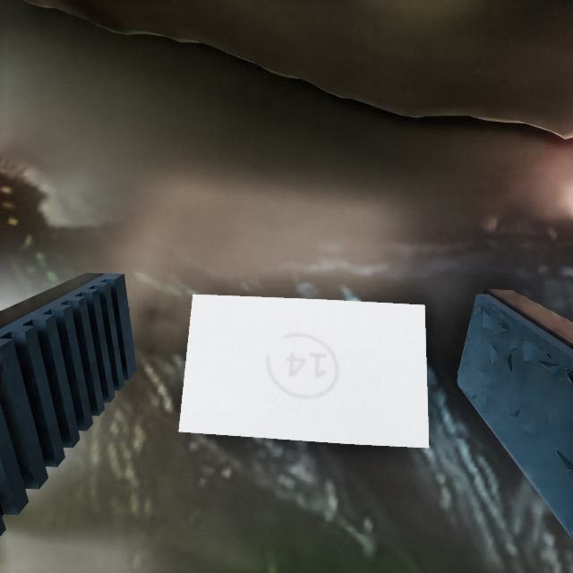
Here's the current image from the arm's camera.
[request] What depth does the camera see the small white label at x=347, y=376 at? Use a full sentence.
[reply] Seen from the camera, the small white label at x=347, y=376 lies at a depth of 8.3 cm.
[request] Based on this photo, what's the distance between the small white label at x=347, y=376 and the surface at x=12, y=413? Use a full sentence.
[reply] Measured point to point, the small white label at x=347, y=376 and the surface at x=12, y=413 are 6.4 cm apart.
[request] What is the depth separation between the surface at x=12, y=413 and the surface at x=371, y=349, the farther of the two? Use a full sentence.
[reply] The depth gap between the surface at x=12, y=413 and the farther surface at x=371, y=349 is 3.8 cm.
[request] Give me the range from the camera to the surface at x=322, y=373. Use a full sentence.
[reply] The camera is separated from the surface at x=322, y=373 by 8.3 cm.
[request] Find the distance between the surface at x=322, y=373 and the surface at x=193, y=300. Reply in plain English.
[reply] Straight-line distance, the surface at x=322, y=373 to the surface at x=193, y=300: 3.8 cm.
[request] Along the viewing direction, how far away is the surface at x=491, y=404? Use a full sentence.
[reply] The estimated depth of the surface at x=491, y=404 from the camera is 6.4 cm.
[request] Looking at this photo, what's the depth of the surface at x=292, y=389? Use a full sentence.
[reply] The picture puts the surface at x=292, y=389 at a depth of 8.3 cm.
